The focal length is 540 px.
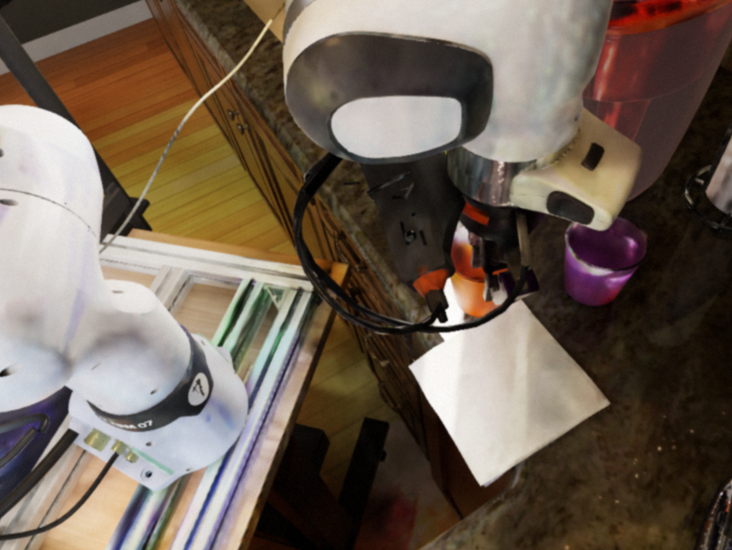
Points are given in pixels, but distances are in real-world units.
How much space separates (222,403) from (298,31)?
1.494 feet

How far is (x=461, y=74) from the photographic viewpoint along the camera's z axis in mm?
265

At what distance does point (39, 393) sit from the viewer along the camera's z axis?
1.170 feet

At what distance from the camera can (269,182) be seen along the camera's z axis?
153.3cm

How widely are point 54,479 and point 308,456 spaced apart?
27.88 inches

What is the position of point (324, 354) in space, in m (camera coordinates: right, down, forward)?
(-0.128, 0.246, 1.680)

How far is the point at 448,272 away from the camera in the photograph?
35.6 centimetres

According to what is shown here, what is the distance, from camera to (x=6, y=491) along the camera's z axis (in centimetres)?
65.6

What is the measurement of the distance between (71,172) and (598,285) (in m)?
0.498

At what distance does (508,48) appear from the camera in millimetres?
262

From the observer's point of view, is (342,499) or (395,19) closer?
(395,19)

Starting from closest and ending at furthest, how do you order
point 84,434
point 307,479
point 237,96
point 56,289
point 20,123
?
1. point 56,289
2. point 20,123
3. point 84,434
4. point 307,479
5. point 237,96

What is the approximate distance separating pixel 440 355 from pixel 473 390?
53 millimetres

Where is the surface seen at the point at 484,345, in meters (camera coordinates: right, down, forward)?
(0.132, 0.079, 0.595)

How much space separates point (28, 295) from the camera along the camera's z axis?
34.2cm

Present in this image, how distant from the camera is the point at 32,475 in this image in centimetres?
61.4

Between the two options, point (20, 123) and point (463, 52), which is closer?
point (463, 52)
